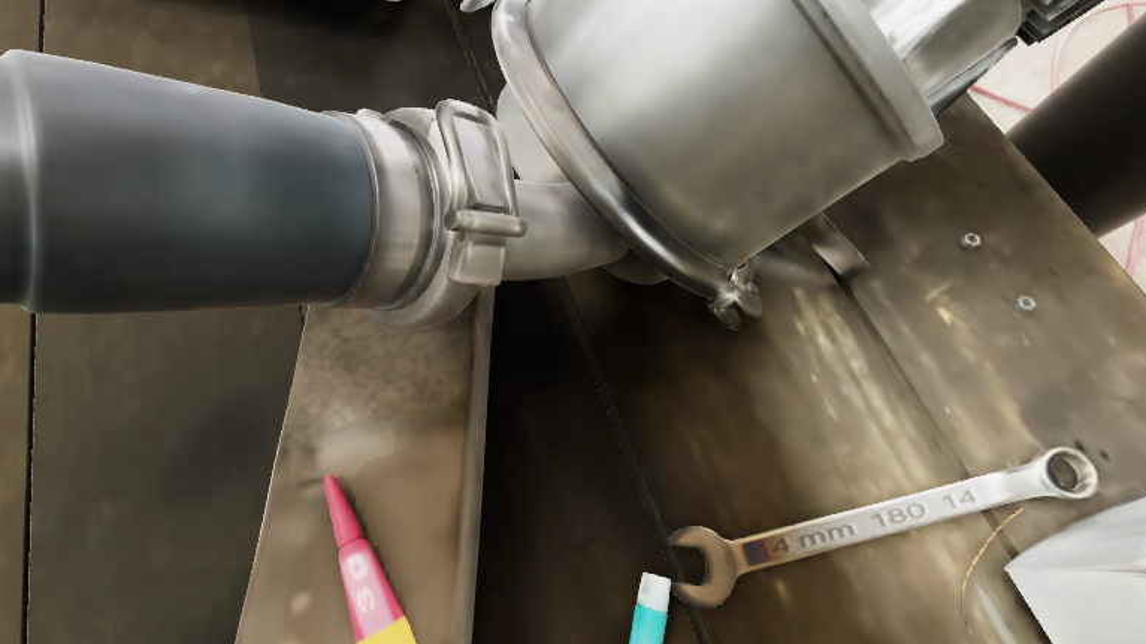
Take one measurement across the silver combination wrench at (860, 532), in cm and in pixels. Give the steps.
Actual span ≈ 18.9 cm
Opposite edges: (705, 566), (1101, 480)
Span in pixels = √((1101 - 705)² + (566 - 480)²) = 405 px
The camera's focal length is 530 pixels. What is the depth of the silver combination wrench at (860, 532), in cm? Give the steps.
Depth = focal length × actual span / span in pixels = 530 × 18.9 / 405 = 24.7 cm
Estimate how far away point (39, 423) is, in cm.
28.5
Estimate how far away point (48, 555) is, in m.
0.260
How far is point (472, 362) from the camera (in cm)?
22.3
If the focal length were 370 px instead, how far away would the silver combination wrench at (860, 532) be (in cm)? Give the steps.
Depth = focal length × actual span / span in pixels = 370 × 18.9 / 405 = 17.3 cm
